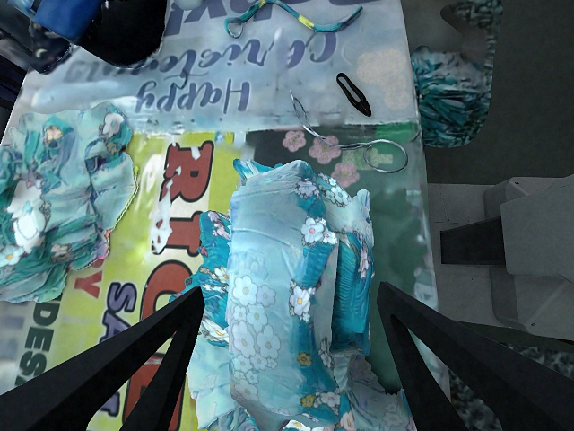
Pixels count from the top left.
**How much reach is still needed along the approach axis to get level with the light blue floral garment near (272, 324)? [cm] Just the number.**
3.7

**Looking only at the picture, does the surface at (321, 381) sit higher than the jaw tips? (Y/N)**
N

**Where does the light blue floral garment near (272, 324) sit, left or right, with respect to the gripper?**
left

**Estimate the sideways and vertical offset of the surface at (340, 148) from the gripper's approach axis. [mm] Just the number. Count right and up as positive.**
(85, 32)

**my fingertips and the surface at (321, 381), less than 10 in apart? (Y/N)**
Y

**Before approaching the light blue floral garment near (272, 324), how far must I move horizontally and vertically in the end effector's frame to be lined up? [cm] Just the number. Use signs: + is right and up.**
(-1.4, -7.1)

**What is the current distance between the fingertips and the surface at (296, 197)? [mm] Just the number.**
105

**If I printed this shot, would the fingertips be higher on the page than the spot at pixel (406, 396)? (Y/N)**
Y

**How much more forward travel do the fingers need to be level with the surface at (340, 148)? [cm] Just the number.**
29.6

